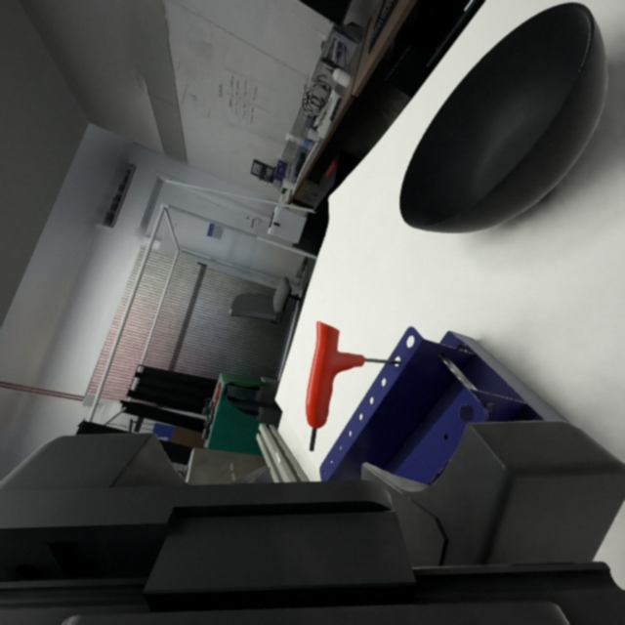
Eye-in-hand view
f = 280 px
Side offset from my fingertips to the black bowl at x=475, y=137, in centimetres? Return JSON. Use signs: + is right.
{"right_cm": 17.4}
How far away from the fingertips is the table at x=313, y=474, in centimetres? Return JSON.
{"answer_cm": 38.3}
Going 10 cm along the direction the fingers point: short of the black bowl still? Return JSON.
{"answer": true}
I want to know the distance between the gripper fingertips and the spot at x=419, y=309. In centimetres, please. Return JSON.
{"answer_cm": 25.0}
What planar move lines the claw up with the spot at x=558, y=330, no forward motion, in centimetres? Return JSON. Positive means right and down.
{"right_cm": 17.3, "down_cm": -4.8}
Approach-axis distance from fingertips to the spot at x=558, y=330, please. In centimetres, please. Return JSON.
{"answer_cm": 7.1}
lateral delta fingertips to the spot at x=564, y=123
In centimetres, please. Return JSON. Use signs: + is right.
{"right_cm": 15.4}
